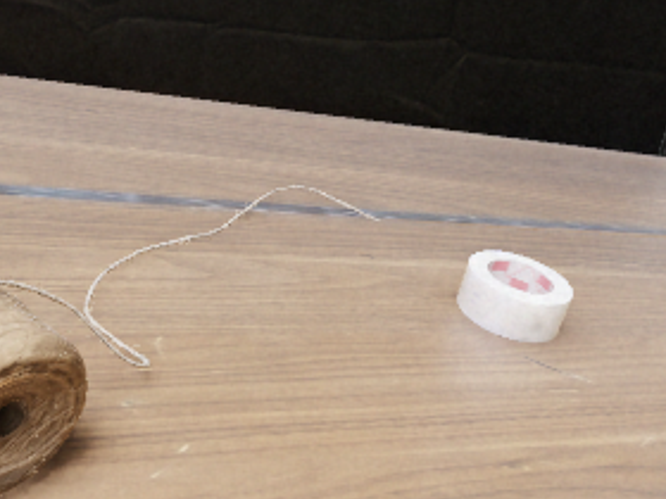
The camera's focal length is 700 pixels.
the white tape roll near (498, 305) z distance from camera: 425 mm
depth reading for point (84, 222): 444 mm
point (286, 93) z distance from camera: 767 mm
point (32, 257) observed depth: 393 mm
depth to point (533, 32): 849 mm
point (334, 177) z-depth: 616 mm
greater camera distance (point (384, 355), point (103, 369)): Point (384, 355)
